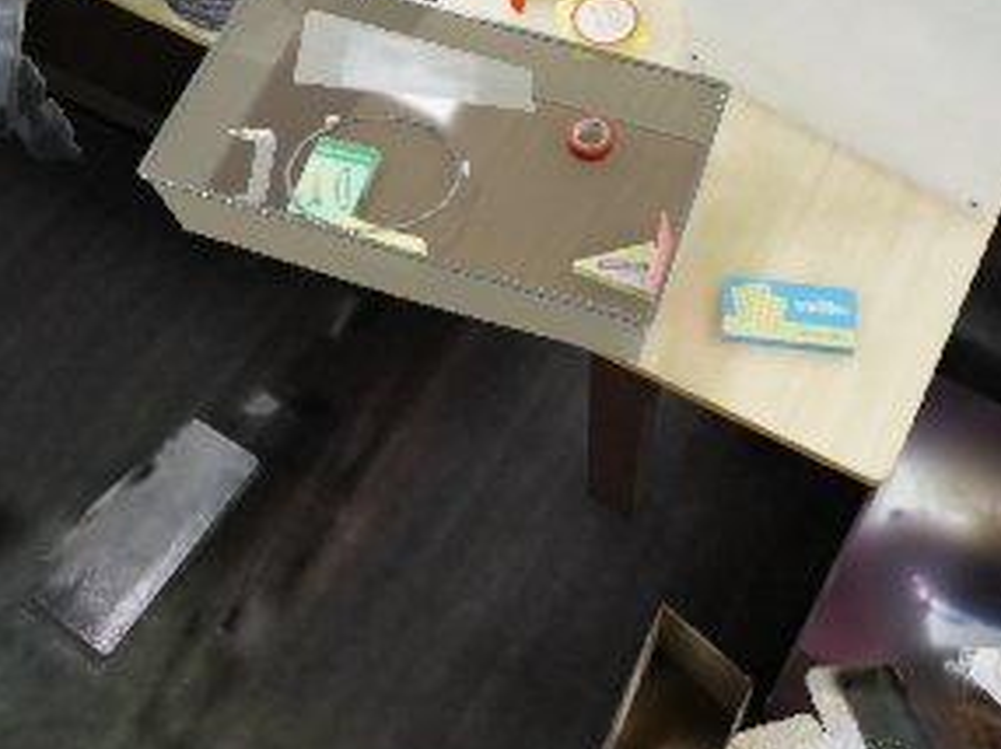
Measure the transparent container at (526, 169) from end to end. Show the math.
Real span ≈ 52.4 cm
Edge pixels: (189, 85), (685, 223)
Span in pixels = √((685 − 189)² + (223 − 85)²) = 515 px
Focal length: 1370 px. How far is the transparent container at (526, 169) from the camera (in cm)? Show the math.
Distance from the camera = focal length × real span ÷ span in pixels = 1370 × 52.4 ÷ 515 = 139.4 cm
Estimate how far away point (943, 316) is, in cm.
141.3
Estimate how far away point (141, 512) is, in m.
2.08
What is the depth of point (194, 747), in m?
1.93
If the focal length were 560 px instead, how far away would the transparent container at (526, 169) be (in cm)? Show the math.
Distance from the camera = focal length × real span ÷ span in pixels = 560 × 52.4 ÷ 515 = 57.0 cm
